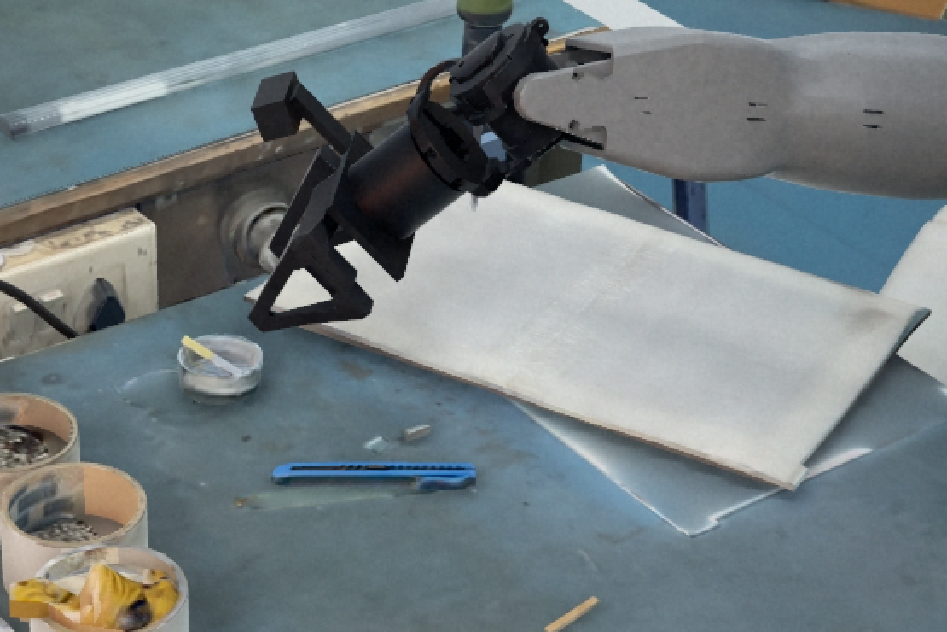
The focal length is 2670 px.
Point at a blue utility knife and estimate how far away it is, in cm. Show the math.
Pixel: (417, 480)
Edge pixels: (271, 476), (475, 476)
Size in the image = 475 − 271 = 204 px
Actual size ≈ 12.7 cm
Distance from the camera = focal length × actual size / size in the image = 2670 × 12.7 / 204 = 166.2 cm
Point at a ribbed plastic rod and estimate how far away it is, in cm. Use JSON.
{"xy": [110, 93], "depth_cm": 210.8}
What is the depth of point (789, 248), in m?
3.51
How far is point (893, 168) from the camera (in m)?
1.66
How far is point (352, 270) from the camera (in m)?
1.65
